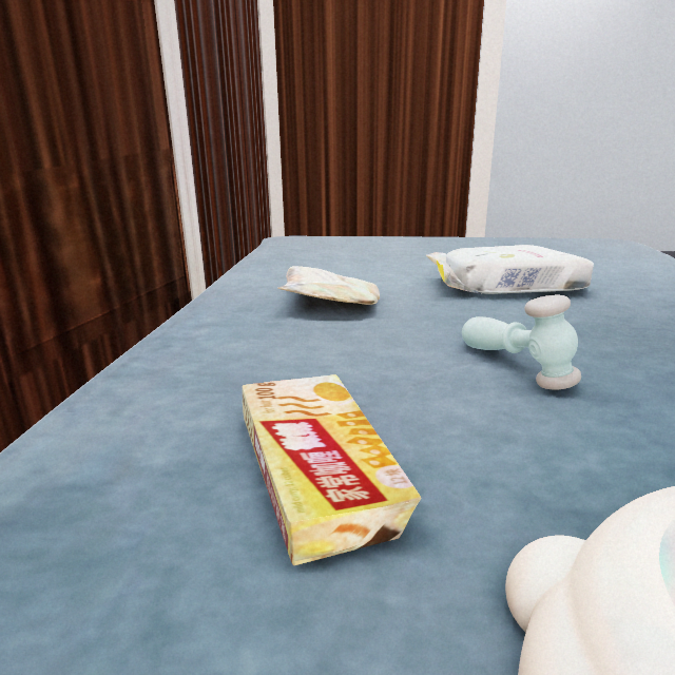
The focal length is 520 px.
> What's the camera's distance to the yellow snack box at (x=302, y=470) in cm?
Estimated at 27.8 centimeters.
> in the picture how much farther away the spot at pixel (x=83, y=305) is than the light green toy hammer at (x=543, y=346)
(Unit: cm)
By about 58.6 centimeters.
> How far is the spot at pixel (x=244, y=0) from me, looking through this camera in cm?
It's about 126.7 centimeters away.
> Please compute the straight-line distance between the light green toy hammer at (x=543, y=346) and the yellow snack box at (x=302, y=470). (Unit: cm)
It's about 22.4 centimeters.
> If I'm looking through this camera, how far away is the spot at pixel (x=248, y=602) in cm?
Close to 23.1 centimeters.
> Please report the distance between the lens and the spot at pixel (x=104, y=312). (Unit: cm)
Depth: 100.3 centimeters.
